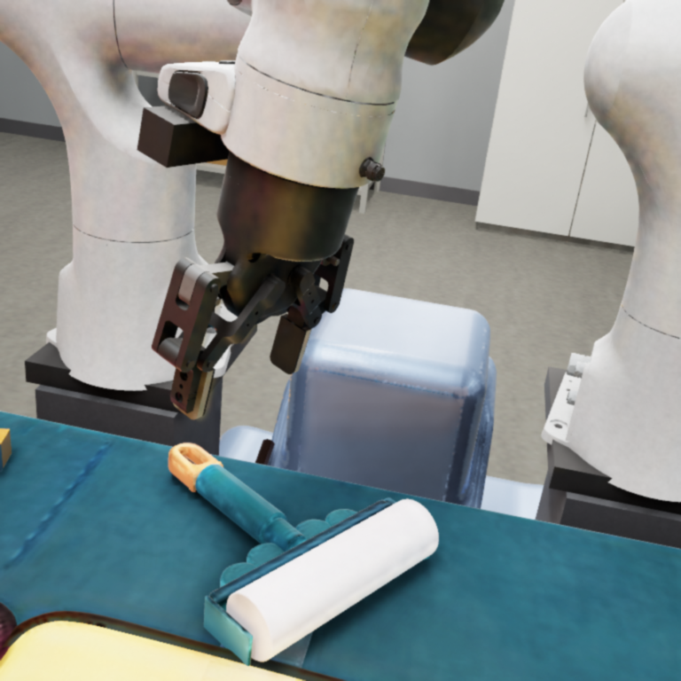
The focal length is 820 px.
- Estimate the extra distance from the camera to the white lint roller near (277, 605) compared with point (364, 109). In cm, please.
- 8.6 centimeters.
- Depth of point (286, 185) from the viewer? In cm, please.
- 42.5 centimeters.
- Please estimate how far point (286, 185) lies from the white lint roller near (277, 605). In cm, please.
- 24.9 centimeters.
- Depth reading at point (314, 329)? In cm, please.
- 90.1 centimeters.
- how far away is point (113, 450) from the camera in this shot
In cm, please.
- 69.6 centimeters.
